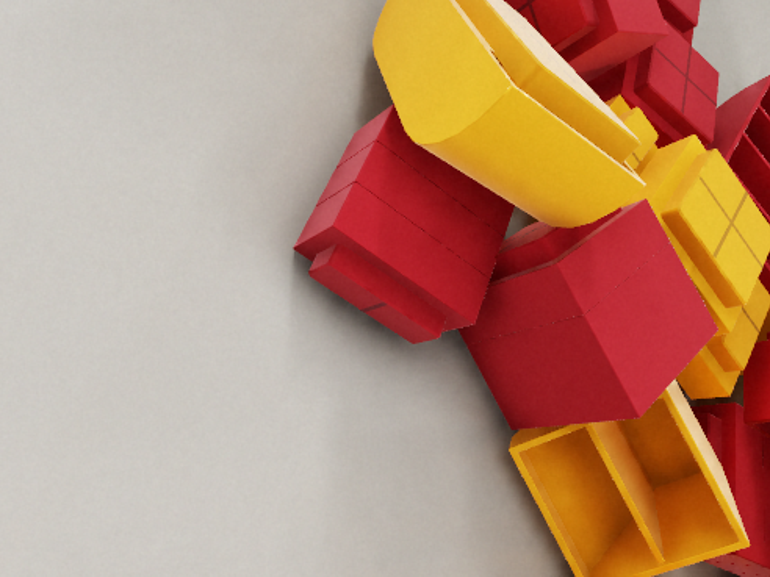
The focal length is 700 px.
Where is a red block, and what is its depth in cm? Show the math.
Position in the image: (545, 341)
Endpoints: (483, 376), (683, 267)
Size in the image = sqrt((683 - 483)**2 + (376 - 267)**2) = 228 px
Physical size ~ 4.4 cm
Distance = focal length * physical size / size in the image = 700 * 4.4 / 228 = 13.5 cm
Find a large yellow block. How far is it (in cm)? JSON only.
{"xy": [545, 157], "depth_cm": 10.6}
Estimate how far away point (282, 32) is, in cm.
14.0
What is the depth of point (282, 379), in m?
0.118
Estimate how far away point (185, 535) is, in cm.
10.2
